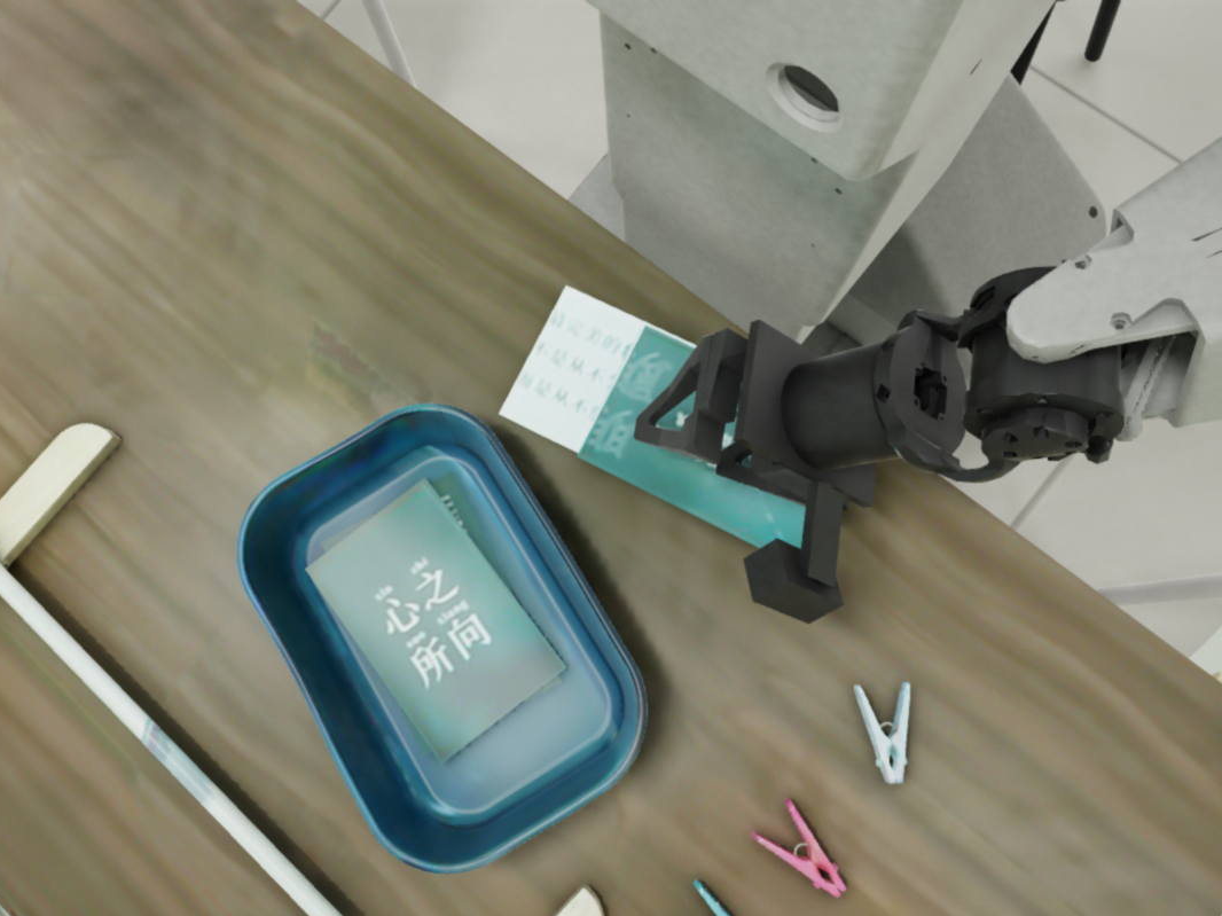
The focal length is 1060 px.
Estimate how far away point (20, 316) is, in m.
0.718
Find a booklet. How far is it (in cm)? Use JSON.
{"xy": [401, 558], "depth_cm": 65.2}
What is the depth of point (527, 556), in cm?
64.9
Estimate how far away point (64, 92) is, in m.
0.744
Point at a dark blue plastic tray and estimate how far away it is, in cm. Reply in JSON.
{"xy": [331, 673], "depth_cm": 62.6}
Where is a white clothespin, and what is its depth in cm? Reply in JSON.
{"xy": [874, 728], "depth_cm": 60.2}
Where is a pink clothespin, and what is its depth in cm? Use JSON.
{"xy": [807, 870], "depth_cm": 59.3}
